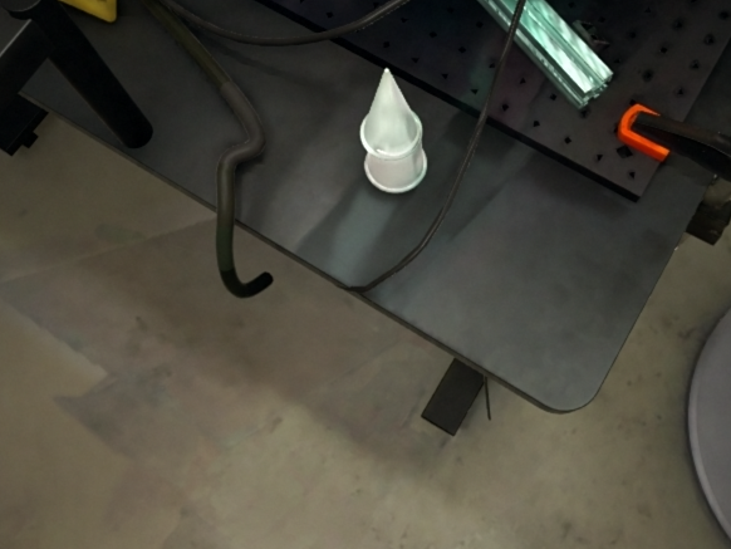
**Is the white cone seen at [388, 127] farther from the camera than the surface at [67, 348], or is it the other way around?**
the surface at [67, 348]

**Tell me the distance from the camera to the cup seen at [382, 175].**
48.2 centimetres

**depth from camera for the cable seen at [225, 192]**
48.5 centimetres

